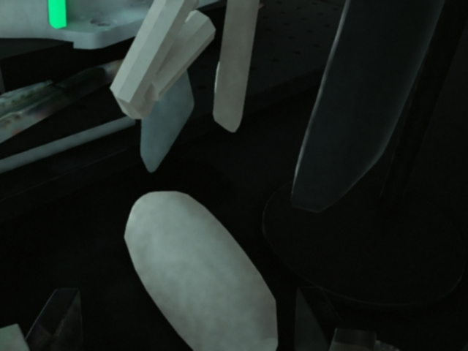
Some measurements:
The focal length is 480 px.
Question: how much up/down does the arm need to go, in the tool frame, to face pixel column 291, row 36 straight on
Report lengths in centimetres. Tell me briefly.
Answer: That's 10.0 cm up, gripper frame.

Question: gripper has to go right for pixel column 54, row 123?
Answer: No.

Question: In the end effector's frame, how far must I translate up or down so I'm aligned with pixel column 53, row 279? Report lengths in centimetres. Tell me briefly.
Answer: The gripper should go 1.3 cm down.

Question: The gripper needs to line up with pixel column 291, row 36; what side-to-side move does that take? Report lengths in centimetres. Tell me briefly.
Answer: Roughly 8.6 cm right for pixel column 291, row 36.

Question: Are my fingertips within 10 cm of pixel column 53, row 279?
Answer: Yes.

